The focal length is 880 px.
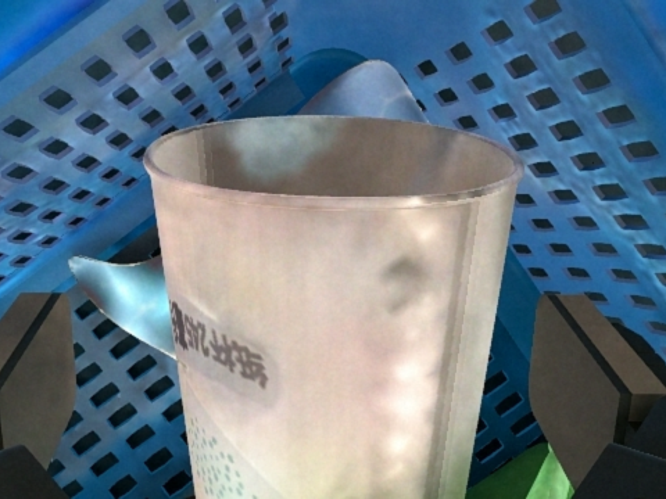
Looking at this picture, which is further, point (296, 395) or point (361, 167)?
point (361, 167)

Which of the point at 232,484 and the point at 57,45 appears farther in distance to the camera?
the point at 232,484

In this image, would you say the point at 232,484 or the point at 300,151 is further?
the point at 300,151

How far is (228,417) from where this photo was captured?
15.9cm

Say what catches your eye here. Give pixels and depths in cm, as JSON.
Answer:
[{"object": "white container", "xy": [286, 351], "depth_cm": 14.8}]

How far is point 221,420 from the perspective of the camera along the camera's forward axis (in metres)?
0.161

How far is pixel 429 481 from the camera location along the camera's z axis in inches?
6.50

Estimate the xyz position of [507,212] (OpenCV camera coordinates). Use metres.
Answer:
(0.031, -0.007, 0.156)

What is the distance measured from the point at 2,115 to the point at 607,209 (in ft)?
0.362

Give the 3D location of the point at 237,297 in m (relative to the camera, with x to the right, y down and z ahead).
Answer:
(-0.016, 0.008, 0.148)

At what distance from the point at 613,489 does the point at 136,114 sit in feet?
0.376

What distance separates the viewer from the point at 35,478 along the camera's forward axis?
8.1cm

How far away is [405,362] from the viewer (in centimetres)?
15.0

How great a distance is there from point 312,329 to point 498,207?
0.038m

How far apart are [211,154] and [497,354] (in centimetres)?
9.6

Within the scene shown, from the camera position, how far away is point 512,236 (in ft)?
0.699

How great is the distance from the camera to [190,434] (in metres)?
0.173

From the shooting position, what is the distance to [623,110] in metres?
0.233
